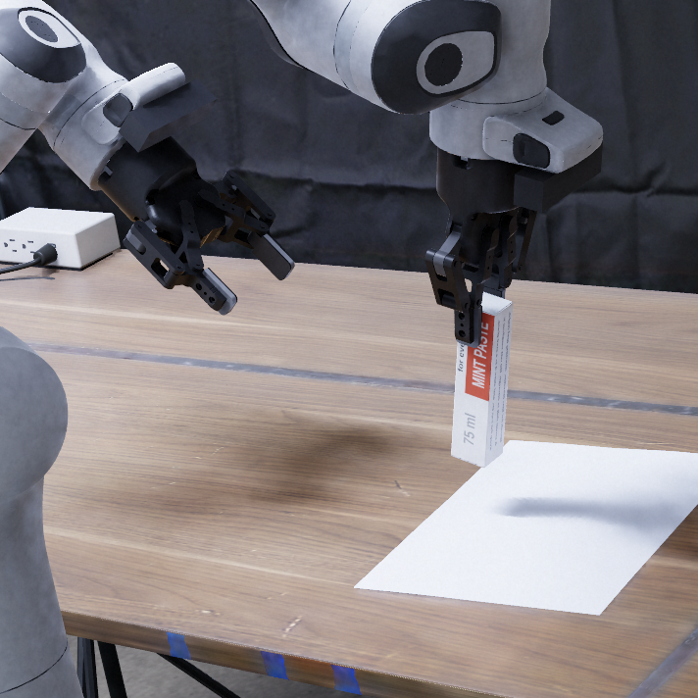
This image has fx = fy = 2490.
- Of the two, the point at (292, 25) and the white power socket box at (36, 248), which one is farther back?
Options: the white power socket box at (36, 248) | the point at (292, 25)
- the white power socket box at (36, 248)
- What is the true 3D distance from the point at (681, 7) to the white paper at (624, 503)?
Options: 1.9m | 1.1m | 0.7m
- 0.7m
- Please report the distance between the lens and the white paper at (624, 503).
Options: 1.1m | 2.0m
- 2.0m
- Can you measure the white power socket box at (36, 248) to the point at (587, 407)?
Options: 0.9m | 0.5m | 0.3m
- 0.9m
- Which of these two is further from the camera: the point at (360, 495), the point at (494, 1)?
Options: the point at (494, 1) | the point at (360, 495)
- the point at (360, 495)
- camera to the point at (69, 485) distance pls
Options: 5.4m | 1.5m | 2.3m | 3.5m
- 2.3m
- Based on this photo, what's the distance between the point at (676, 49) and the point at (69, 485)?
Options: 0.8m | 0.5m
- 0.8m
- Give me the depth of the point at (681, 7).
Options: 10.9m | 5.2m | 1.2m | 2.5m
- 2.5m
